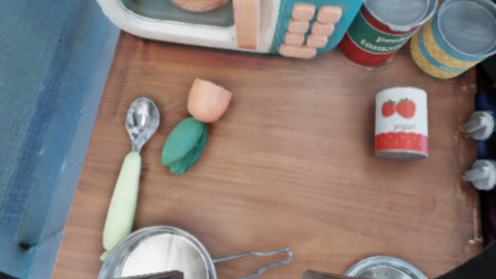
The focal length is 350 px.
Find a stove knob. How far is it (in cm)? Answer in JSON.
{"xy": [483, 128], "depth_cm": 32.9}
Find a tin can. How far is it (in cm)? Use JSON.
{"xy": [456, 50], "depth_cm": 31.7}
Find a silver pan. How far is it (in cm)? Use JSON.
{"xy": [149, 251], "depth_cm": 31.7}
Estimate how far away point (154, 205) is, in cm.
32.8
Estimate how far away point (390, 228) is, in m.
0.33
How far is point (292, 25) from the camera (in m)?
0.30
